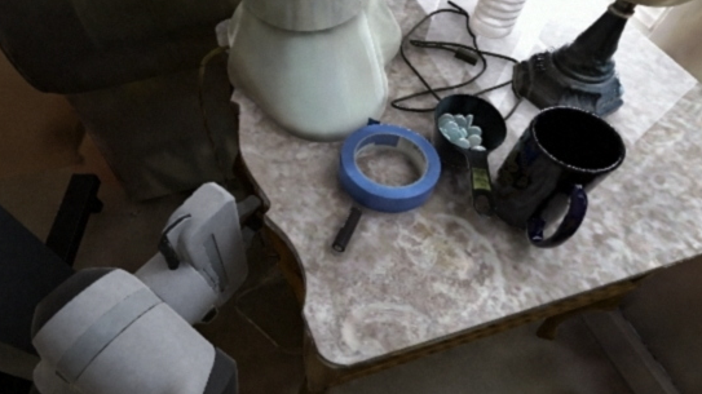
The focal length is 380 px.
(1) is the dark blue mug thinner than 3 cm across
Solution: no
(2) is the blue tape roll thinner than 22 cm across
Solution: yes
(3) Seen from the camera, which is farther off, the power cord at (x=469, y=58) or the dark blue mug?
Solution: power cord
